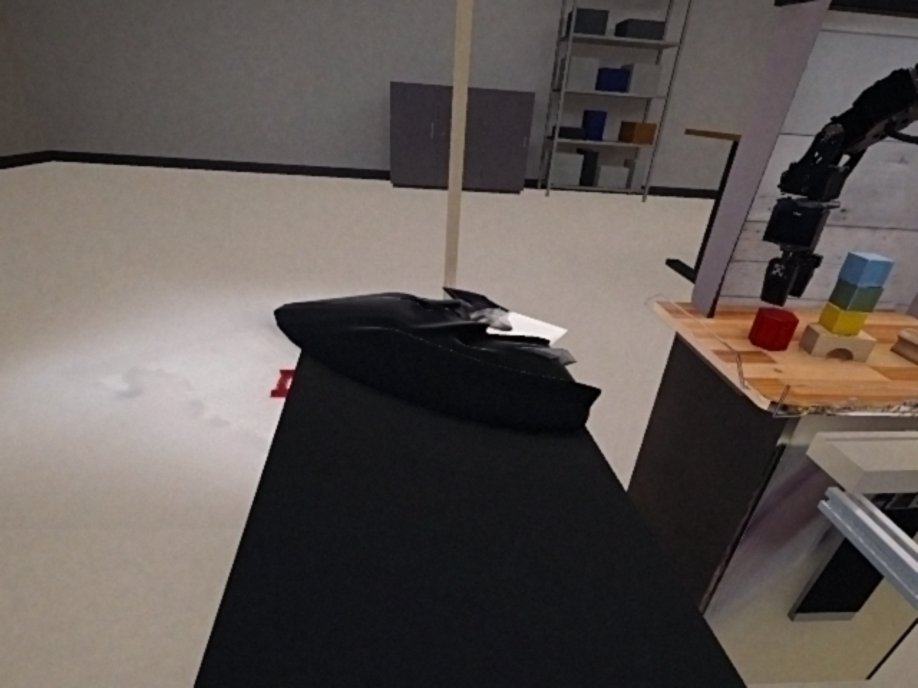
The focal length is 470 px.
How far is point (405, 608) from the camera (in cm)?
26.7
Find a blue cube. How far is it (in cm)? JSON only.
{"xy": [857, 274], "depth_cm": 50.3}
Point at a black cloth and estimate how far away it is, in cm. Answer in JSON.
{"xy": [485, 390], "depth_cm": 43.1}
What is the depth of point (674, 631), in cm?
26.5
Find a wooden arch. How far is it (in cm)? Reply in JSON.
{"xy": [809, 340], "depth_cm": 54.8}
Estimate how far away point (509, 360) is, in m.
0.473
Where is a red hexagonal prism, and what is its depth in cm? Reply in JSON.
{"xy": [768, 333], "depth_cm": 54.3}
